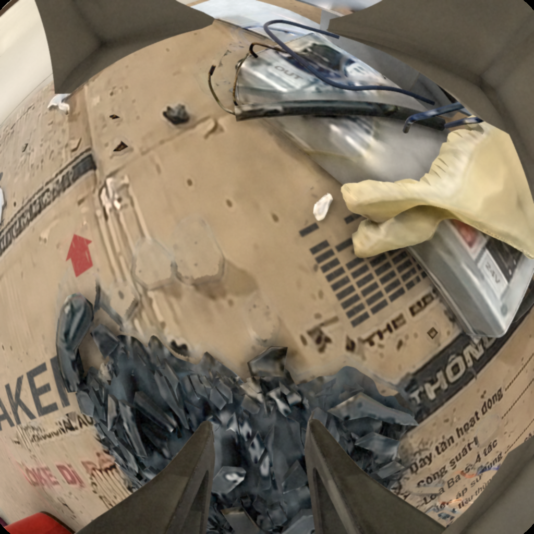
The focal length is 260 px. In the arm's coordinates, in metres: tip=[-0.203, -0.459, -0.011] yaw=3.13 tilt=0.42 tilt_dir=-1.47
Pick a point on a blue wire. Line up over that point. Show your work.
Blue wire: pixel (276, 40)
Spot straight below the gripper: (263, 400)
Gap right in the picture ≈ 0.005 m
Gap up in the picture ≈ 0.186 m
Picture right, in the arm's axes = (cos(yaw), sin(yaw)) = (cos(3.13), sin(3.13)) = (-1.000, 0.012)
Picture up, in the arm's axes = (-sin(yaw), cos(yaw)) = (-0.012, -1.000)
Move = gap right · picture right + gap up · picture up = 0.005 · (-1.000, 0.012) + 0.186 · (-0.012, -1.000) = (-0.007, -0.186) m
New position = tip + move = (-0.203, -0.459) + (-0.007, -0.186) = (-0.210, -0.645) m
Distance to move = √((-0.007)² + (-0.186)²) = 0.186 m
Lined up before moving (within 0.02 m)? 0.186 ≥ 0.02, so no
